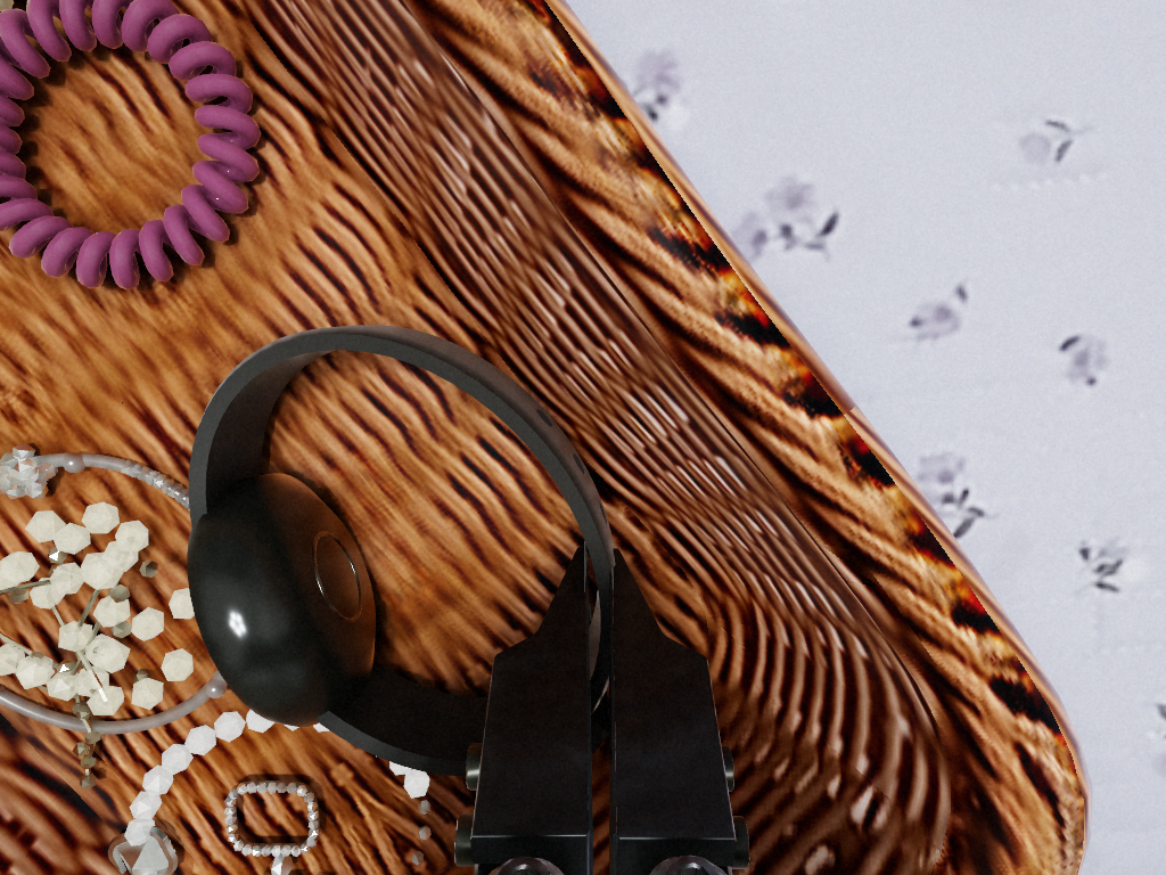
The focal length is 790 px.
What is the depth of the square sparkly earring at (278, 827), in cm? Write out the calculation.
Real span ≈ 1.9 cm
Opposite edges: (226, 827), (319, 827)
Apparent span = 319 - 226 = 93 px
Distance from the camera = focal length * real span / apparent span = 790 * 1.9 / 93 = 16.1 cm
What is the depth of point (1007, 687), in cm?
10.1
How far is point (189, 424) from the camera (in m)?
0.150
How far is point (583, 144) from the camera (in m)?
0.090
